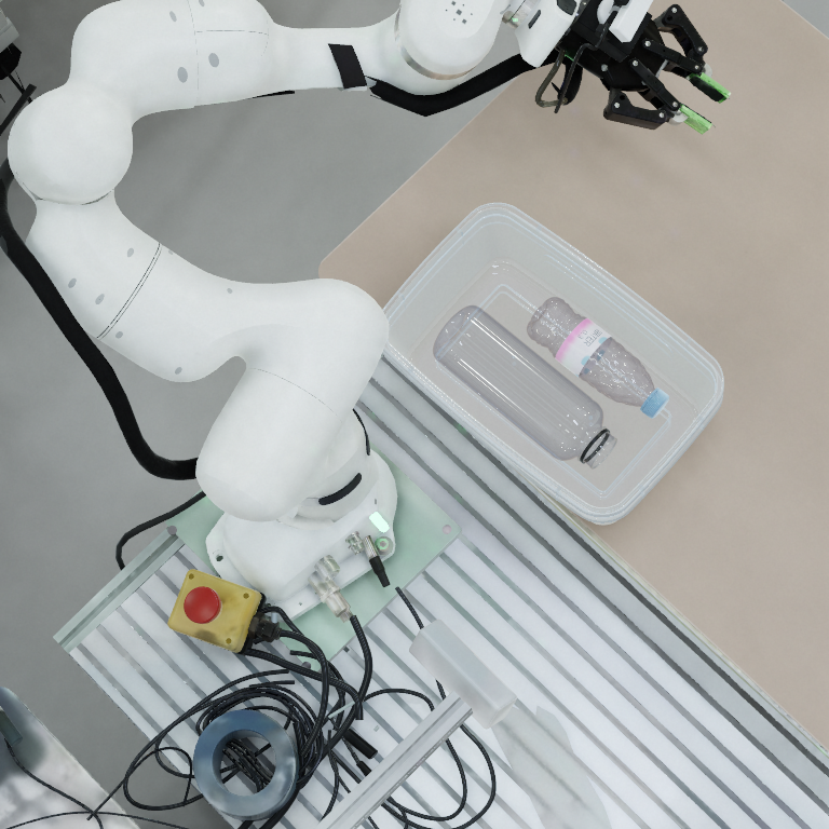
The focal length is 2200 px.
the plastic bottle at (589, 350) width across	0.2ft
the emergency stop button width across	0.2ft
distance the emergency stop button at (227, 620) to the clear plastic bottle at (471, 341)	1.4ft
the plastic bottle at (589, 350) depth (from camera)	7.5ft
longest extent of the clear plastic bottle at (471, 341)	0.7ft
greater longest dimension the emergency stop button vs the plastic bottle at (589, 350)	the plastic bottle
